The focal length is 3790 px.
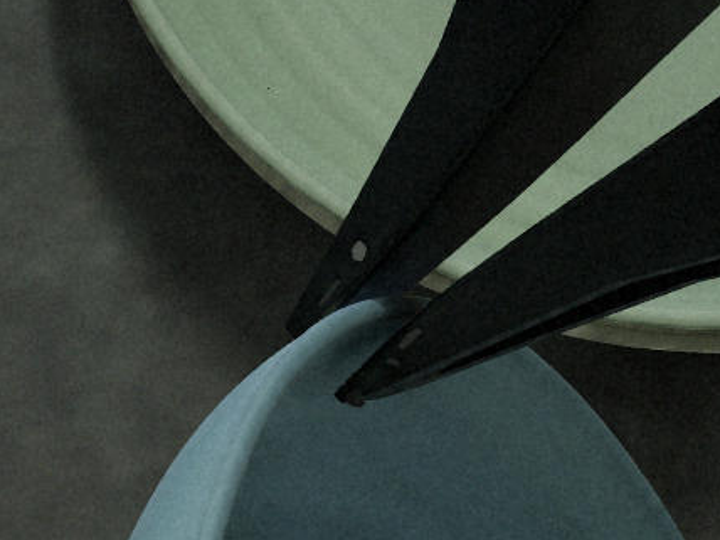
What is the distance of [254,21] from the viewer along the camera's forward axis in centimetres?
58.8

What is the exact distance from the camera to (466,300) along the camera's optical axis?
40.9 cm

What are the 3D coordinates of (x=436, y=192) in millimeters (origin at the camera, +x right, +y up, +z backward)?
(8, 8, -410)

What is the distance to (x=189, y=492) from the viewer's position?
375mm

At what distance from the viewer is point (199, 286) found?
593 mm

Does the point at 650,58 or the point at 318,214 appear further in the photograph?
the point at 318,214

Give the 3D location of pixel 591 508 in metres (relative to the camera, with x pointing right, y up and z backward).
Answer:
(0.029, -0.030, -0.481)

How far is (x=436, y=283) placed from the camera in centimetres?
56.2

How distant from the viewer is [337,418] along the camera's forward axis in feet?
1.445

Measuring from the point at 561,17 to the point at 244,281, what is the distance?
0.656 ft

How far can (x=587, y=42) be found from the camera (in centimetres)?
40.8

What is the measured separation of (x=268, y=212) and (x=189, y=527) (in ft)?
0.758

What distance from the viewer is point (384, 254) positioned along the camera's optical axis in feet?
1.359

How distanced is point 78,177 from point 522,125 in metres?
0.196

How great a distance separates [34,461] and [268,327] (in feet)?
0.138

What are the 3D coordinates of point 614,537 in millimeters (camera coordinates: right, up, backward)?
(33, -34, -485)

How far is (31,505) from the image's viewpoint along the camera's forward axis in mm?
582

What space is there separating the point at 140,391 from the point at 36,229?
3.2 centimetres
